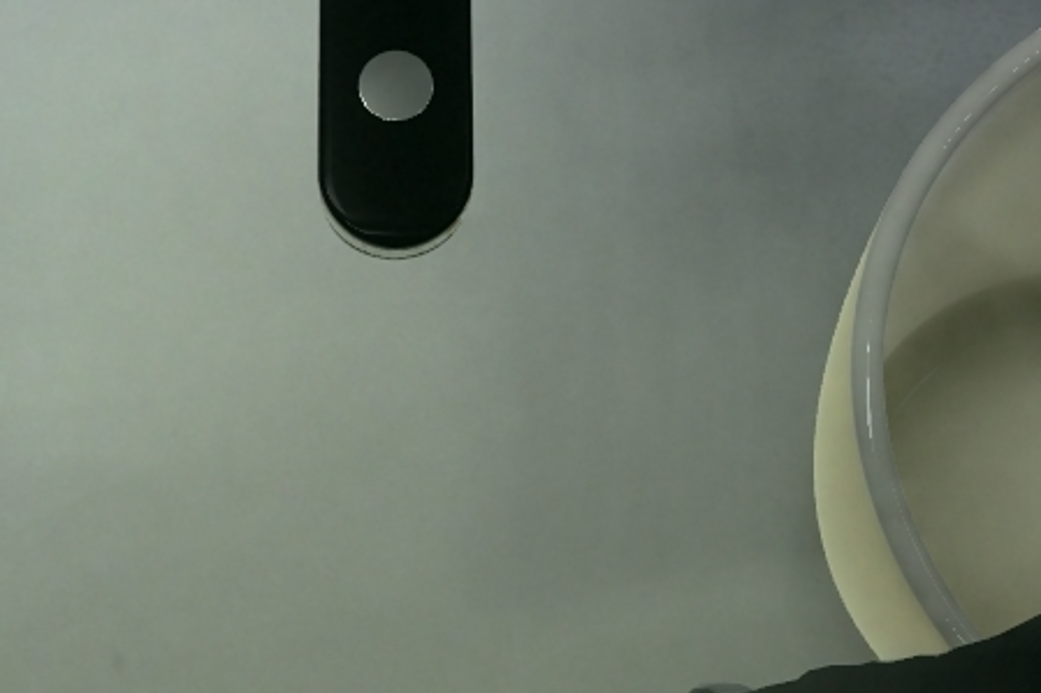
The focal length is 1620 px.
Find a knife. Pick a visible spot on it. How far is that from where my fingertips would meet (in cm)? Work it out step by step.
Where the fingertips would meet: pixel (242, 678), depth ≈ 11.0 cm
Knife: pixel (397, 68), depth ≈ 13.8 cm
Ahead = object depth - fingertip depth = 13.8 - 11.0 = 2.8 cm
Right of the fingertips ≈ 1.2 cm
Down from the fingertips ≈ -4.6 cm
Total distance = sqrt(ahead^2 + right^2 + down^2) = sqrt(2.8^2 + 1.2^2 + (-4.6)^2) = 5.5 cm
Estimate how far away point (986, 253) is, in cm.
21.7
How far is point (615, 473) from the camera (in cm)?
24.9
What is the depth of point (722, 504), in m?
0.245
